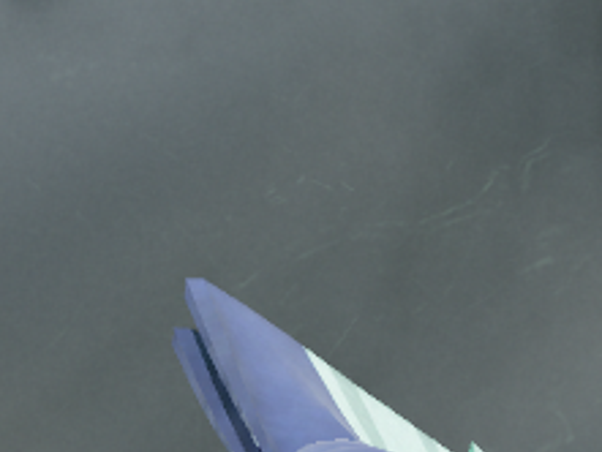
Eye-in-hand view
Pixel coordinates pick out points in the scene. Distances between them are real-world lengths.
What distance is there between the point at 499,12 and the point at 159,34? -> Roughly 12.5 cm.
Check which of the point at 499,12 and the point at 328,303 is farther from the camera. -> The point at 499,12, by depth.
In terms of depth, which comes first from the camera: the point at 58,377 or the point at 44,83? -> the point at 58,377
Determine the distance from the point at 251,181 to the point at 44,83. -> Estimated: 9.5 cm.
